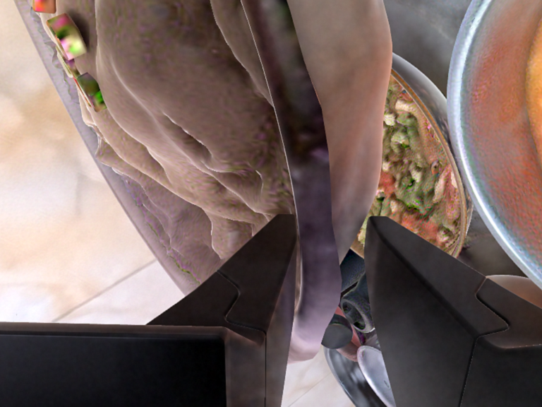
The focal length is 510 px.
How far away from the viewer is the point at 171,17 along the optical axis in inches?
4.15

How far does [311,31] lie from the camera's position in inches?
2.81

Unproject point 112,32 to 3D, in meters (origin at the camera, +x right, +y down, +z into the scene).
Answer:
(-0.035, -0.038, 0.113)

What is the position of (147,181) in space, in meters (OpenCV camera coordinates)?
(-0.050, -0.009, 0.207)

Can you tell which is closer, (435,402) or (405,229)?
(435,402)

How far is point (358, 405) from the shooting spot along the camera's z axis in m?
0.723

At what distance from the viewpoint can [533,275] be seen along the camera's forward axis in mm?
299

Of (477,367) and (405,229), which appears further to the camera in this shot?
(405,229)

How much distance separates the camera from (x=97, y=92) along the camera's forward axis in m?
0.134

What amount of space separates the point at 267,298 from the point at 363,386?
72.0 centimetres

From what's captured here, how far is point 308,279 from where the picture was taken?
0.285ft

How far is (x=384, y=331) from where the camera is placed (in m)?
0.095

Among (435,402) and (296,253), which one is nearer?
(435,402)

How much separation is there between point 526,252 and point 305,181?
275mm

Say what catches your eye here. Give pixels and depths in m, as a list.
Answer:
- vegetable cube (90, 92): 0.133 m

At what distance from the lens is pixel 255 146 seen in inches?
4.79

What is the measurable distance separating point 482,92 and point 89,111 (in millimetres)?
216

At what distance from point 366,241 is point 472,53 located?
19.8 centimetres
